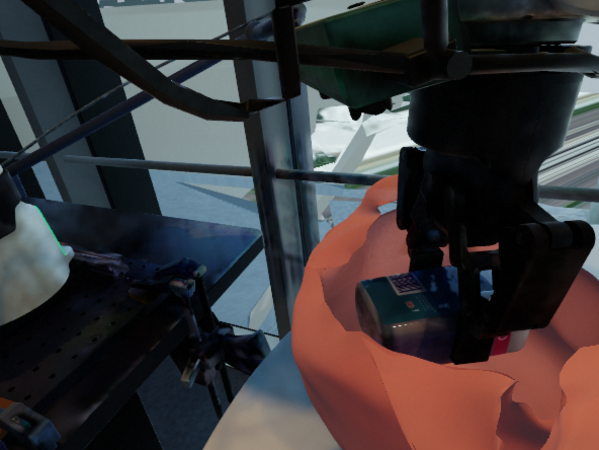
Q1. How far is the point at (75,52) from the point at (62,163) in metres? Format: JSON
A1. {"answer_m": 1.748}

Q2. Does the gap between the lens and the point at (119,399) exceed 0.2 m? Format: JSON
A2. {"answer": true}

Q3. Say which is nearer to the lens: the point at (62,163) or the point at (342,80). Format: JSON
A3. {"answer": "point at (342,80)"}

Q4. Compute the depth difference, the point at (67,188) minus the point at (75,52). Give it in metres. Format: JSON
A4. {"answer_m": 1.503}

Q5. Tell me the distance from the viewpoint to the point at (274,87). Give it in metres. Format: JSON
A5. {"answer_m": 1.137}

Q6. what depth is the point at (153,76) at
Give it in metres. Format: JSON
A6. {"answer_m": 0.074}

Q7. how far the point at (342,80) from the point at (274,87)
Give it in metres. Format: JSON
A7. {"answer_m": 1.095}

